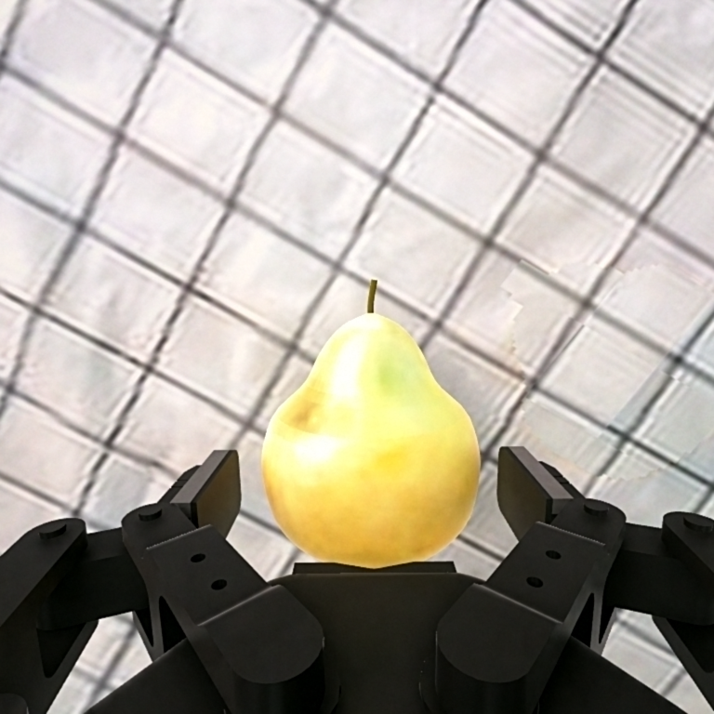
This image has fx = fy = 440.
Relative to the spot at pixel (451, 473), how far back does the spot at pixel (336, 301) sit?
[1] 5.6 cm
[2] 2.8 cm
[3] 1.4 cm
[4] 11.1 cm
-> 1
Out of the spot at pixel (66, 257) and the yellow fruit at pixel (404, 449), which one is the farther away?
[1] the spot at pixel (66, 257)
[2] the yellow fruit at pixel (404, 449)
-> 1
Say the depth of the spot at pixel (51, 494).
[1] 38.9 cm
[2] 76.2 cm
[3] 19.8 cm
[4] 149.5 cm
-> 3
Would the spot at pixel (309, 401) be farther from the viewpoint than the spot at pixel (207, 323)?
[1] No
[2] Yes
-> 1
What is the distance between the camera and the spot at pixel (442, 383)?
[1] 18.8 cm
[2] 30.8 cm
-> 1
dist the spot at pixel (51, 494) to the spot at pixel (336, 301)?
[1] 15.4 cm
[2] 31.3 cm
[3] 63.7 cm
-> 1
What's the spatial distance between the spot at pixel (207, 323) and the yellow fruit at pixel (404, 449)?
[1] 16.5 cm
[2] 10.5 cm
-> 2
